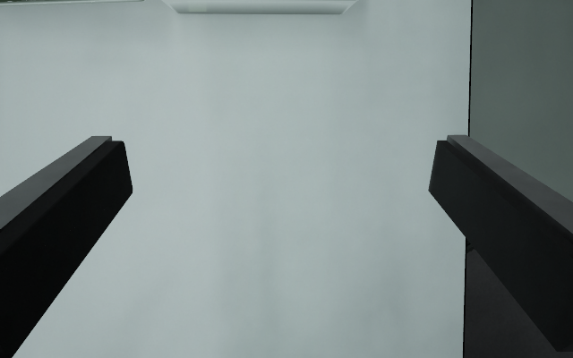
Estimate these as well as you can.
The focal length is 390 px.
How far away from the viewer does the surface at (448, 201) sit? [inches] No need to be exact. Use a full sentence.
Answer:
In camera coordinates, the surface at (448, 201) has a depth of 3 in.
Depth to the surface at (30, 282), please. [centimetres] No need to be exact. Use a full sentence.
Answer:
In camera coordinates, the surface at (30, 282) has a depth of 5 cm.
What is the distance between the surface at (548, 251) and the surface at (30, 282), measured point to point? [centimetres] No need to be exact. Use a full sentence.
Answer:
The surface at (548, 251) and the surface at (30, 282) sit about 7 cm from each other.
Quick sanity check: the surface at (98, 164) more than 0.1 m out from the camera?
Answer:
No
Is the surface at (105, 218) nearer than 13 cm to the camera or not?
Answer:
Yes
